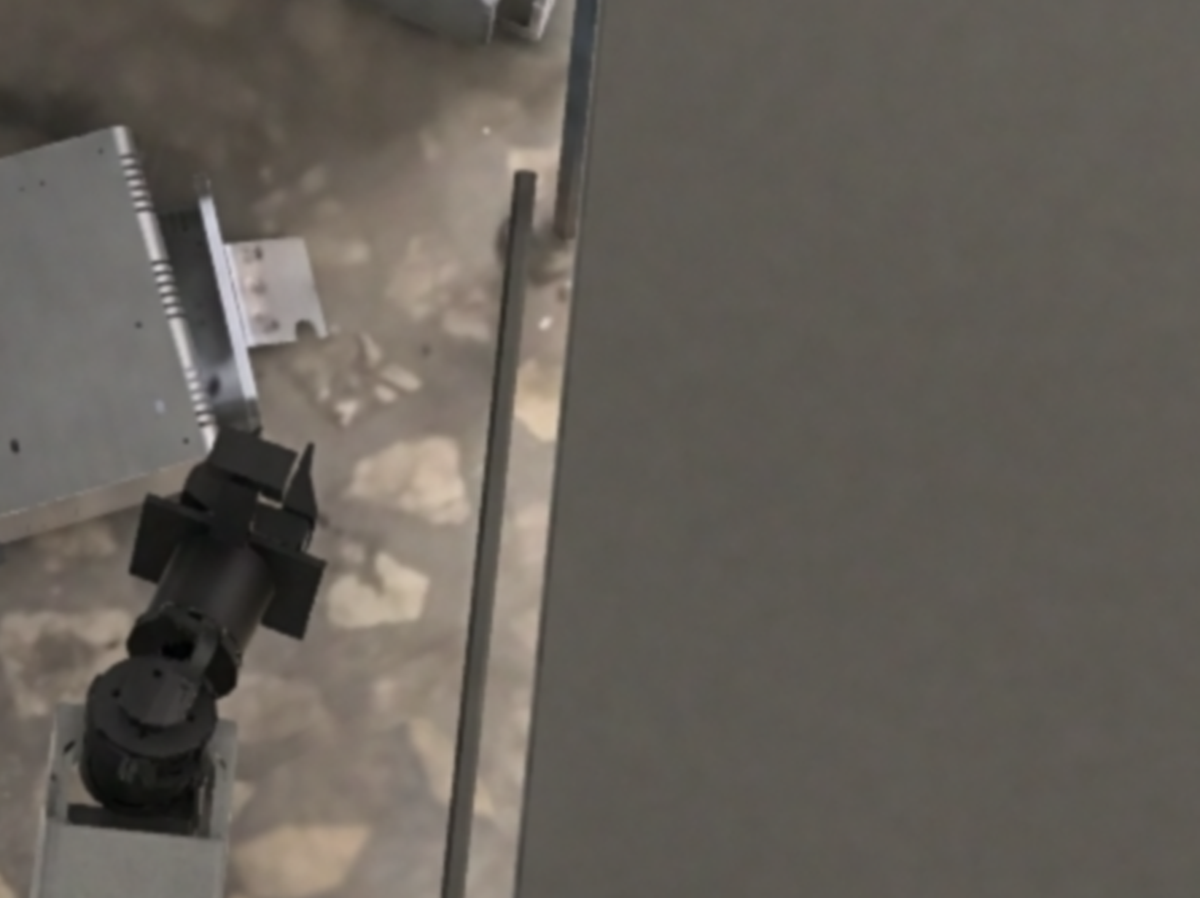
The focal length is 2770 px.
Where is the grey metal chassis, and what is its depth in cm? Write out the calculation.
Pixel: (65, 251)
Endpoints: (4, 158), (105, 513)
Span in the image = √((105 − 4)² + (513 − 158)²) = 369 px
Real span ≈ 26.7 cm
Distance from the camera = focal length × real span / span in the image = 2770 × 26.7 / 369 = 200.4 cm
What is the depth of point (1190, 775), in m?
1.268
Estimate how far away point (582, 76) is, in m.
1.653
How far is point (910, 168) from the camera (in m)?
1.308
